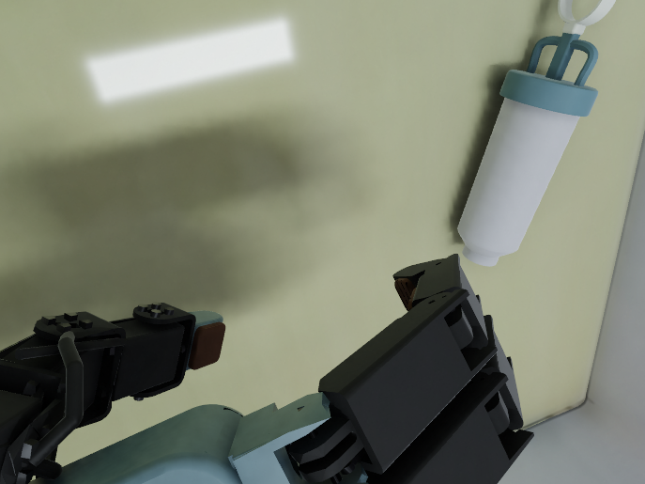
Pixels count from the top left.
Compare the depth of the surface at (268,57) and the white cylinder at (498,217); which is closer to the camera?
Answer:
The surface at (268,57).
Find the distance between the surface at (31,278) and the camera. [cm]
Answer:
Around 26.0 centimetres.
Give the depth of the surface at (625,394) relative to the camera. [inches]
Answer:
Around 19.3 inches.
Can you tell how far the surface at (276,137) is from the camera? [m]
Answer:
Around 0.271 metres.
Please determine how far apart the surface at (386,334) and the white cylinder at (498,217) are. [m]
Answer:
Around 0.211 metres.
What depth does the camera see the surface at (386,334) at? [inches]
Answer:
Around 4.9 inches.
